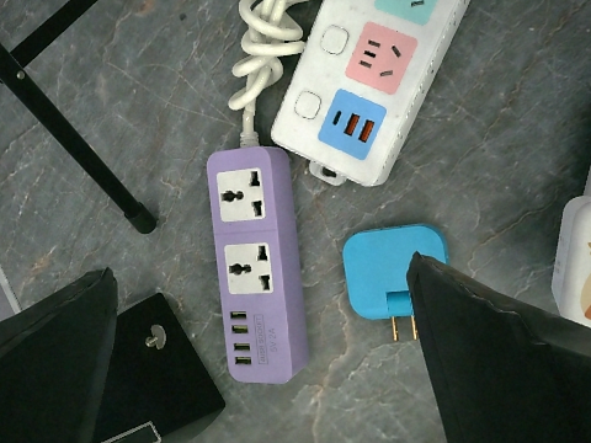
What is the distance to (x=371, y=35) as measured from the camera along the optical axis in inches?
12.24

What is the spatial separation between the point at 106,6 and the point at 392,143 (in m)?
0.27

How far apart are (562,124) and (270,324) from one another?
0.711ft

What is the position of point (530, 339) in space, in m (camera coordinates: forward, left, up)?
(0.084, -0.037, -0.019)

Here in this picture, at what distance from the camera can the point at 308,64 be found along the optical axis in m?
0.33

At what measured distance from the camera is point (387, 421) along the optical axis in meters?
0.36

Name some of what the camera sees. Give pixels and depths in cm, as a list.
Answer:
- long white power strip (357, 76): 31.6 cm
- black music stand (65, 15): 32.2 cm
- purple power strip (251, 297): 35.7 cm

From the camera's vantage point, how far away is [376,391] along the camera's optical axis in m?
0.36

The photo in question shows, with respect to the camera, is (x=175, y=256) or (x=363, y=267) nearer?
(x=363, y=267)

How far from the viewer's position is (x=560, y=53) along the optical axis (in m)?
0.30

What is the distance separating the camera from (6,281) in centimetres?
51.3

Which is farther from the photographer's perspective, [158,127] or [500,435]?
[158,127]

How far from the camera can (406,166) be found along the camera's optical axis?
340 millimetres

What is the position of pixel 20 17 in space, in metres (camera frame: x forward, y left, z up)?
(0.458, 0.237, 0.176)

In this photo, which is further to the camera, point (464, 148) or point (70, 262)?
point (70, 262)

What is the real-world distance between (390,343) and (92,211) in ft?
0.87

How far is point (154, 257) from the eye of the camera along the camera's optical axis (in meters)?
0.42

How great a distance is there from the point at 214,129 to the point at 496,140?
197mm
